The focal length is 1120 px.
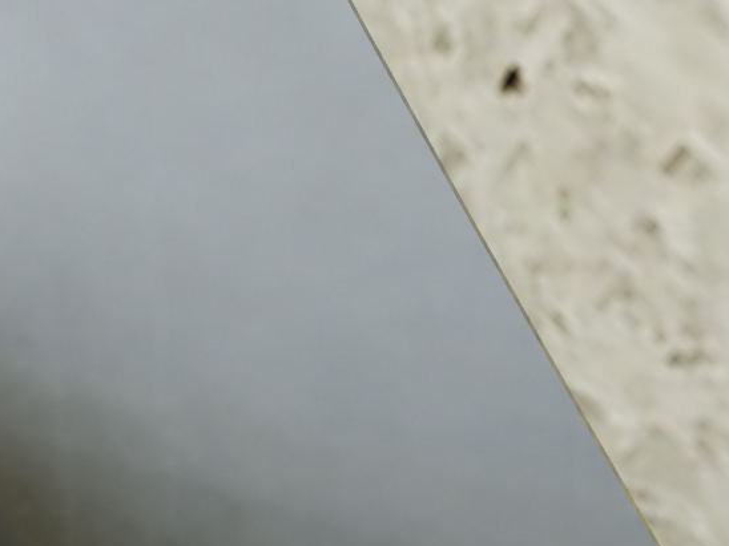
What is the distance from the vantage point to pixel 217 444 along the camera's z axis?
0.264 feet

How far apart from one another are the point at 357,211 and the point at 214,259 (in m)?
0.012

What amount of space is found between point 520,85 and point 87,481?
2.85 inches

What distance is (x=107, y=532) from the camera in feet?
0.293

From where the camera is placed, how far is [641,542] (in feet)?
0.225

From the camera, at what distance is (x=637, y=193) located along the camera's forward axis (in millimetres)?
129

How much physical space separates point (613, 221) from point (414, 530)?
6.7 centimetres

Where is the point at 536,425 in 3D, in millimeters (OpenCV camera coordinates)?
(10, 9, 68)

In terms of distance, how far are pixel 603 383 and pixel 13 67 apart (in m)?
0.089

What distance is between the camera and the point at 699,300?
129 millimetres

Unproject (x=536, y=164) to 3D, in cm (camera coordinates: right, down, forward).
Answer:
(2.1, -1.3, 13.6)

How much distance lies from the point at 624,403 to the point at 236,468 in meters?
0.073

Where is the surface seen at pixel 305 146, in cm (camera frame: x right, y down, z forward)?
(-0.4, -0.8, 6.9)

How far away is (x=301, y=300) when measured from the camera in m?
0.073

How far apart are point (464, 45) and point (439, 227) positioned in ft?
0.247

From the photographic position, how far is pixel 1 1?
2.97 inches

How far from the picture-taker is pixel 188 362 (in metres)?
0.079

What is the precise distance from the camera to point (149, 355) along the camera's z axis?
80 millimetres
